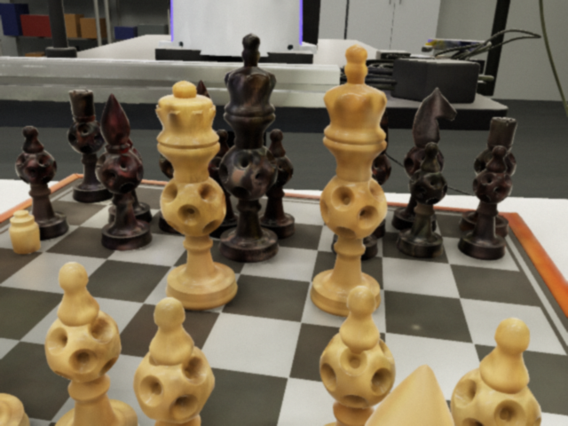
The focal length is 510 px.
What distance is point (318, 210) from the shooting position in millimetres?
370

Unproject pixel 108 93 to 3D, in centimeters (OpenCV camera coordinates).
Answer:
(-17.8, -12.1, 51.4)

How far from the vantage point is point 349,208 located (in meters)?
0.224

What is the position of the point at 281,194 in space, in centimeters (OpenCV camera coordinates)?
(-0.1, -1.1, 31.8)

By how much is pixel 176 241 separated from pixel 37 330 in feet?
0.342

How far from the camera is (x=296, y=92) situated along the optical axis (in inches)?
20.26

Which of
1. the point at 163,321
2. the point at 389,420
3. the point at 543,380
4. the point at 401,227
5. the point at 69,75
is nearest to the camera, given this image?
the point at 389,420

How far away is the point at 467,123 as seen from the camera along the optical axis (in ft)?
1.916

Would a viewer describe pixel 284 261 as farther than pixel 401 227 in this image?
No

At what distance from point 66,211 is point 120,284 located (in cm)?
11.6

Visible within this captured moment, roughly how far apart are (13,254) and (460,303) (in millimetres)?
248

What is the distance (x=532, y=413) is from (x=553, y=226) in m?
0.327

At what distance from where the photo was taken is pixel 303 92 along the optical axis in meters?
0.515

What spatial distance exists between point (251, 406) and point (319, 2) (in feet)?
3.707

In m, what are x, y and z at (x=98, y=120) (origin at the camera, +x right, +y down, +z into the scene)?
(-0.198, -0.099, 0.542)

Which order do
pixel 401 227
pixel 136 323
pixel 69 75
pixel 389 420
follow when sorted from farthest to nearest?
1. pixel 69 75
2. pixel 401 227
3. pixel 136 323
4. pixel 389 420

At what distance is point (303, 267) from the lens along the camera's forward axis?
0.289 meters

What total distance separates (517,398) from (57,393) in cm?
15.8

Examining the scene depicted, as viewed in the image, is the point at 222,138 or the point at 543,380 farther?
the point at 222,138

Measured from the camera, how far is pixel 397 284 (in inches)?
10.81

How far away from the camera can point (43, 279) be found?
26.7 cm

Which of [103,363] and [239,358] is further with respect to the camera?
[239,358]

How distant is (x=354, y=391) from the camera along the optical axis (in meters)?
0.135
